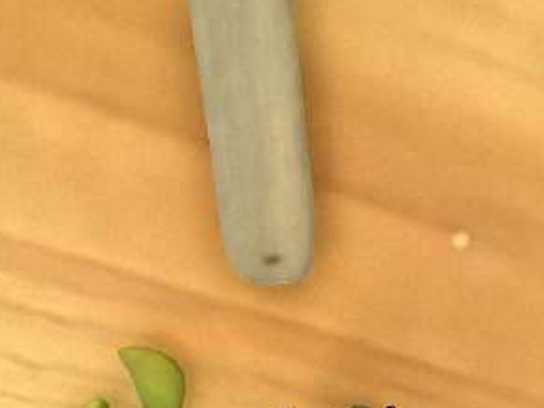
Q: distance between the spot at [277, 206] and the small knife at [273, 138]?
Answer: Straight line: 1.4 cm.
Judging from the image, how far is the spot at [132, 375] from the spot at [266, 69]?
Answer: About 7.6 cm, straight-line.
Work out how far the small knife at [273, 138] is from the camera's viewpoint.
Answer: Approximately 11.0 cm.
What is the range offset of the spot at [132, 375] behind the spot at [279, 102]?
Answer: by 2.3 cm
